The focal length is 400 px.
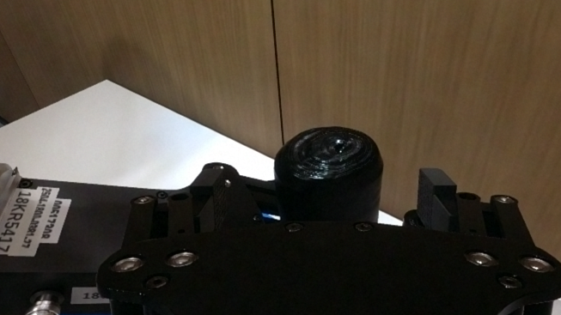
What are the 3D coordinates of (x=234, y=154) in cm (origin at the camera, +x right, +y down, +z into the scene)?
(-8.8, -0.8, 77.9)

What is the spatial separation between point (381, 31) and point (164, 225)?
1.364 feet

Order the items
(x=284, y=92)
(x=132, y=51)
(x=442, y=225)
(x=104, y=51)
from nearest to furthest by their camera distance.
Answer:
(x=442, y=225), (x=284, y=92), (x=132, y=51), (x=104, y=51)

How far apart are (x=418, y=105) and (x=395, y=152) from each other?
9.2 centimetres

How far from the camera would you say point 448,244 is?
84mm

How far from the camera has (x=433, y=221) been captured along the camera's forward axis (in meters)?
0.127

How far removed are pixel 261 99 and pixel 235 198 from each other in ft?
1.682

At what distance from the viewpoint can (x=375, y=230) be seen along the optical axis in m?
0.091

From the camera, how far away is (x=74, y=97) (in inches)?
38.52

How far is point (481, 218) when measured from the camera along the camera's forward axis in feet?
0.337

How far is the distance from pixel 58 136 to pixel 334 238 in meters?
0.903

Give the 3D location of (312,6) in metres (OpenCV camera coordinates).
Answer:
(0.043, -0.201, 0.511)

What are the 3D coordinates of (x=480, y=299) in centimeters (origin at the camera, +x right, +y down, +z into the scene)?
(3.4, 2.4, 6.6)

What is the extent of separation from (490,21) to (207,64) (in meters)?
0.498

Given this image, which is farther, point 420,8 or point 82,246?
point 420,8

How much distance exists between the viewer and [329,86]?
0.570 meters

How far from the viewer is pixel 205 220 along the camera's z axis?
12.4 cm

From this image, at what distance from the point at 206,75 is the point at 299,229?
69.9 cm

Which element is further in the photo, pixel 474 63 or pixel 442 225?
pixel 474 63

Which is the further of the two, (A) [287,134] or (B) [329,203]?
(A) [287,134]

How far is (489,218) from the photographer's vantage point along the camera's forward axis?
0.114 m

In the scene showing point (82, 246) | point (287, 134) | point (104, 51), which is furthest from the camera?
point (104, 51)

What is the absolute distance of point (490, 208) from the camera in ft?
0.375
